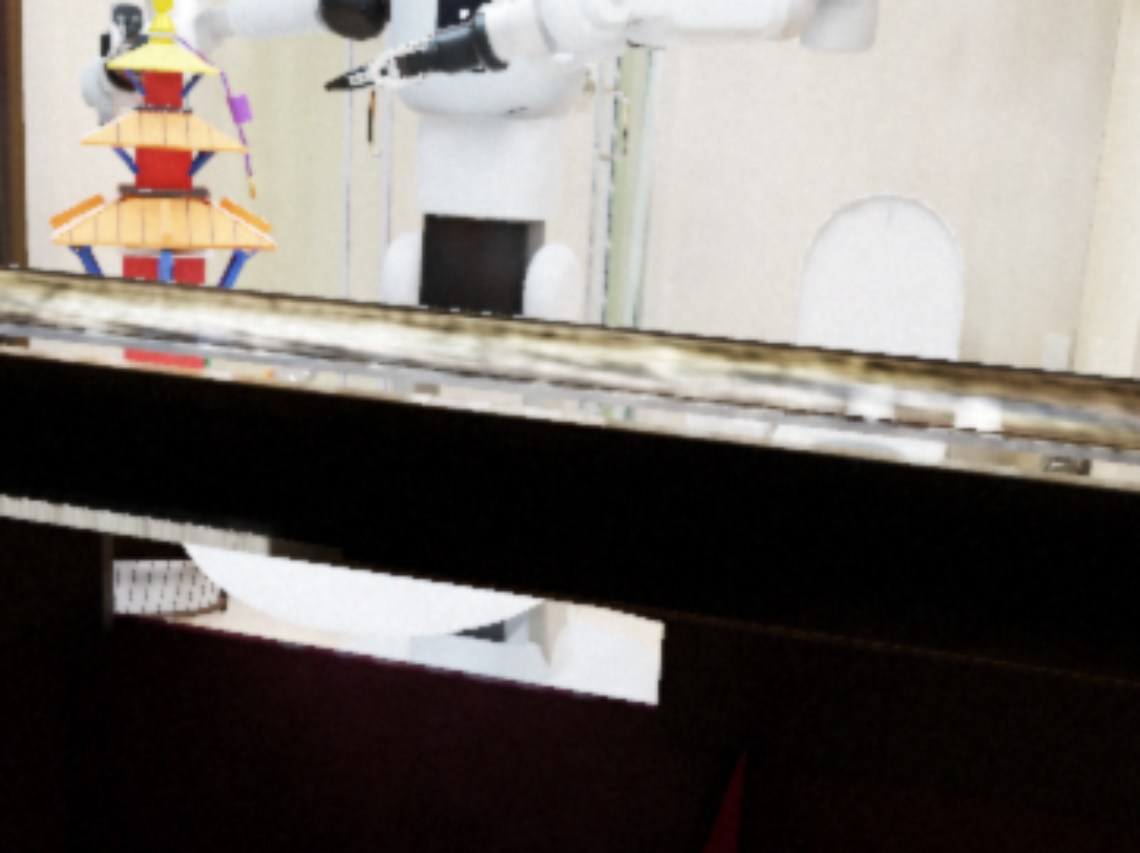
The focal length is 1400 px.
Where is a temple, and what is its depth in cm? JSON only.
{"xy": [177, 228], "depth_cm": 151.1}
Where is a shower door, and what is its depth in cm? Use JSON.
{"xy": [593, 231], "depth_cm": 325.7}
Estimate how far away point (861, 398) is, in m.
1.007
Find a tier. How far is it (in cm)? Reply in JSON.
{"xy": [155, 158], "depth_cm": 154.7}
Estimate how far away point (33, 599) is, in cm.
155.6
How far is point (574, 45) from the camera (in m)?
1.462
